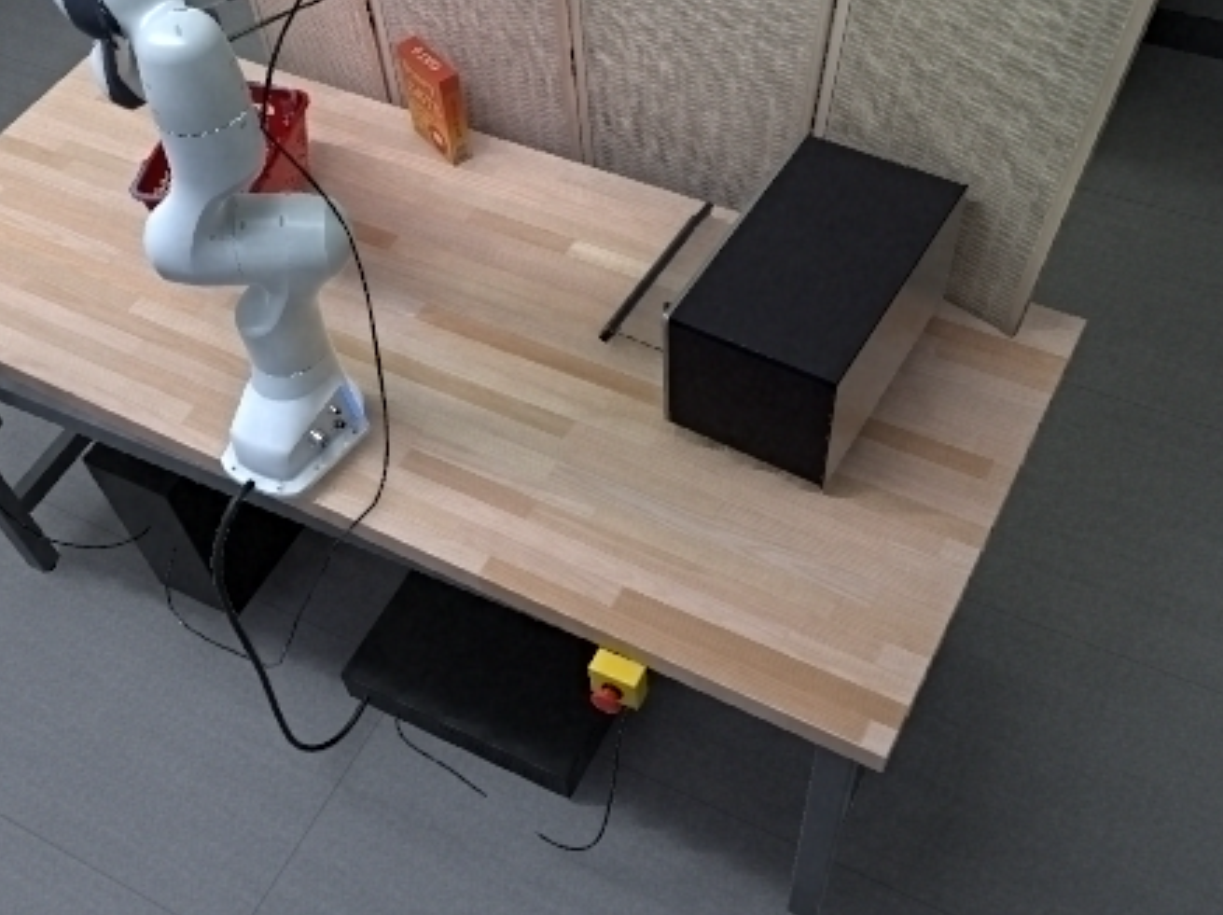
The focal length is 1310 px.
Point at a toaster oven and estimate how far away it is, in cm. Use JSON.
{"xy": [810, 300], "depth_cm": 162.5}
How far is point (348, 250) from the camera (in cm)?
158.5
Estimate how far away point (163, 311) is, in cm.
204.8
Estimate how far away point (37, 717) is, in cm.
255.6
